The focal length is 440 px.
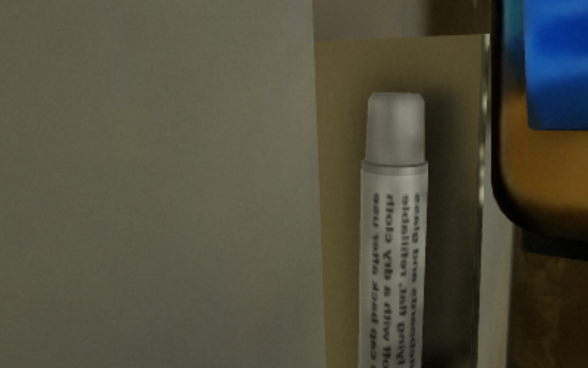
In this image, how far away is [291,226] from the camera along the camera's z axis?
14.2 centimetres

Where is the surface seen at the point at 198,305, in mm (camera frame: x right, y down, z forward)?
(-21, 29, 114)

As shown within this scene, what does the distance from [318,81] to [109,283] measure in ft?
0.276

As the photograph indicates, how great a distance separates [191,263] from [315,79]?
70 millimetres

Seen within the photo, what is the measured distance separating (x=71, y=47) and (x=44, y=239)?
33 millimetres

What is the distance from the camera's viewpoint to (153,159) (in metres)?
0.099

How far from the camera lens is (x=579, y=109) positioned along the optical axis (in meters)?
0.150

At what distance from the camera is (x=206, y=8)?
0.343 feet

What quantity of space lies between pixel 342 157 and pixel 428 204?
0.108 feet

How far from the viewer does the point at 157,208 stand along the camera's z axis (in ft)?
0.332

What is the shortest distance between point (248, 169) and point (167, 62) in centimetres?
3.6

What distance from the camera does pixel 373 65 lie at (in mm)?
131

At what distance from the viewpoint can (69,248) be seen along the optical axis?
87mm

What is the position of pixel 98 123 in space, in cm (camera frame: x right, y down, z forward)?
(-3.4, -1.1, 8.8)

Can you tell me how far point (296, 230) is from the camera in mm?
145

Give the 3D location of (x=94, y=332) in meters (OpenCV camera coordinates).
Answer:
(-0.036, 0.027, 0.093)

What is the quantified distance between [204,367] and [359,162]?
0.072 meters

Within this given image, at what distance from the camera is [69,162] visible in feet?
0.280
